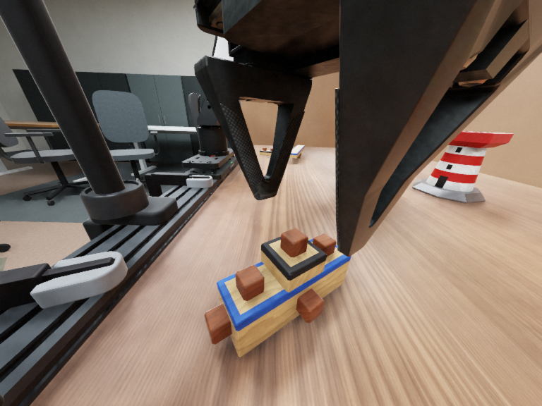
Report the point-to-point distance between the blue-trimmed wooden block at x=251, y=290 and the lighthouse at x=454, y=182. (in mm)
Around 429mm.
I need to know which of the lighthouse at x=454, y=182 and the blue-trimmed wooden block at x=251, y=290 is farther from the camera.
The lighthouse is deeper.
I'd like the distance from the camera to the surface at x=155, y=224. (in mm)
Around 187mm.
